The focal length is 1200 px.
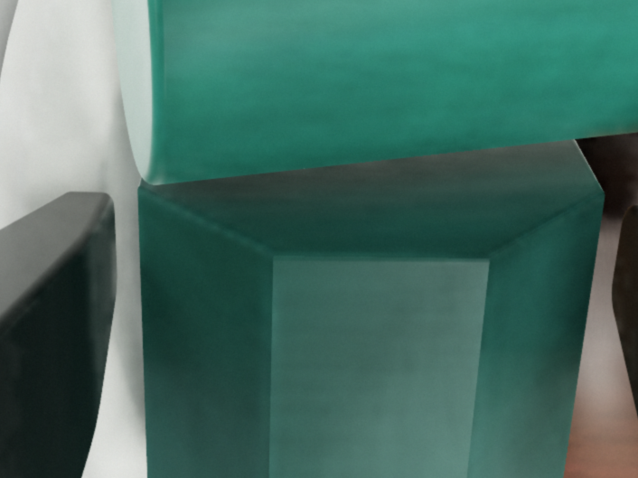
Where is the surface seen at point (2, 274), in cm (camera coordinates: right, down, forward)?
(-2.2, 0.3, 8.5)

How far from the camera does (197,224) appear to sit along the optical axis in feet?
0.30

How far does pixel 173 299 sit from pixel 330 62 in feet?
0.09

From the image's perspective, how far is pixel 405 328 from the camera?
0.295 feet

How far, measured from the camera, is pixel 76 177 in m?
0.11

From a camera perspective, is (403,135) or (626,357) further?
(626,357)

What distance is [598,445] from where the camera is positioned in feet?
0.43

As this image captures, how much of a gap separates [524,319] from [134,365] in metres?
0.05

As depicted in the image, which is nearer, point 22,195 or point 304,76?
point 304,76

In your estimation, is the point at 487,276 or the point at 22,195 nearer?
the point at 487,276

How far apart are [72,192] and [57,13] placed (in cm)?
1.6

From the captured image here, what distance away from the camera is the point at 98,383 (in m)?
0.10

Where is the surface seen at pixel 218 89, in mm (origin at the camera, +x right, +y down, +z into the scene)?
(-7, -10, 77)

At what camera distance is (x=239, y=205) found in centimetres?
9.3

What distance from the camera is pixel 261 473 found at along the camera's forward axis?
97mm

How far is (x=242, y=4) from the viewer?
0.07 metres

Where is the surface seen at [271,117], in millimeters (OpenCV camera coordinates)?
(-3, -8, 80)

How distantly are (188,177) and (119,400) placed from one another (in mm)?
46

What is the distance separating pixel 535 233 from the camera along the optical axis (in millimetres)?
91

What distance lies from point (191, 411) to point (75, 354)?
0.50 inches
